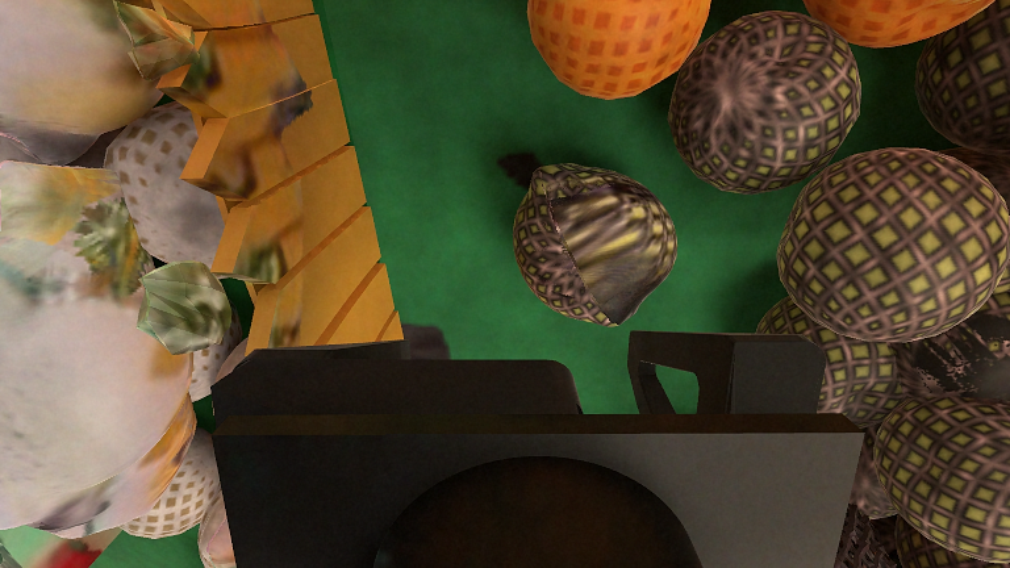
### Tell me how wide the netted fruit at [600, 222] is. [cm] No need to be exact. Answer in a sentence.
From the image, the width of the netted fruit at [600, 222] is estimated at 7 cm.

### Find the depth of the netted fruit at [600, 222]. [cm] No need to be exact. Answer in a sentence.
Looking through the camera, the netted fruit at [600, 222] is about 22 cm away.

